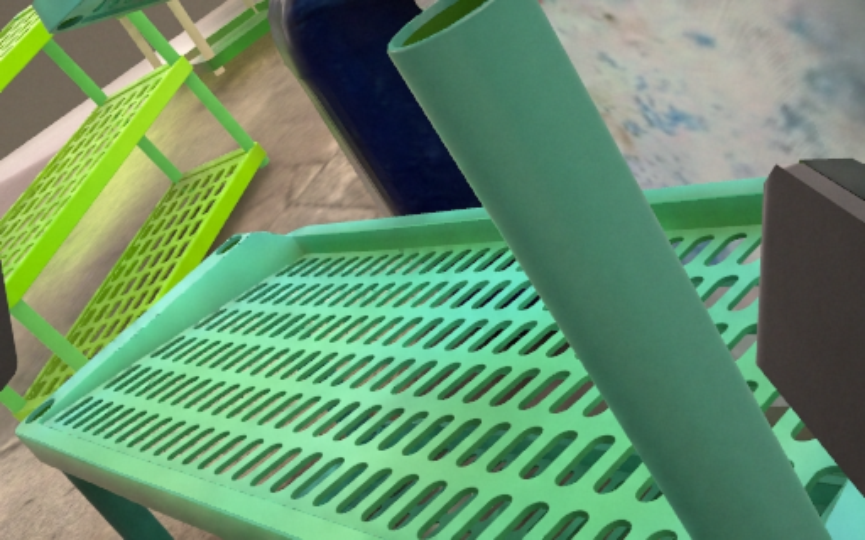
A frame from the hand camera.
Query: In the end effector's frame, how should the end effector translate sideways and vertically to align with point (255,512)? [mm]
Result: left 51, then down 190
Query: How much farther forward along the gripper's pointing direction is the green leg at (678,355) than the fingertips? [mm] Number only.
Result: 77
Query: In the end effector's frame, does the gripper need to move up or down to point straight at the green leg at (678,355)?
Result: down
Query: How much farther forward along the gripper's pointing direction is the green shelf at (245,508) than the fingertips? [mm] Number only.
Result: 267
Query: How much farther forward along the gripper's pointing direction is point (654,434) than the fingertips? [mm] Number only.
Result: 80
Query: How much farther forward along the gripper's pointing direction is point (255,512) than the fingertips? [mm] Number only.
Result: 261
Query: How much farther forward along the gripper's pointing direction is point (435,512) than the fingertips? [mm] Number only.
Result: 213
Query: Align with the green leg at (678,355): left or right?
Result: right
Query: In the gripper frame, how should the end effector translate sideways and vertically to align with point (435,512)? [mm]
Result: right 14, then down 161
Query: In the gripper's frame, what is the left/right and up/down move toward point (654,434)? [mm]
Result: right 45, then down 59
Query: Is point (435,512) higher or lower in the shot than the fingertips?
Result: lower
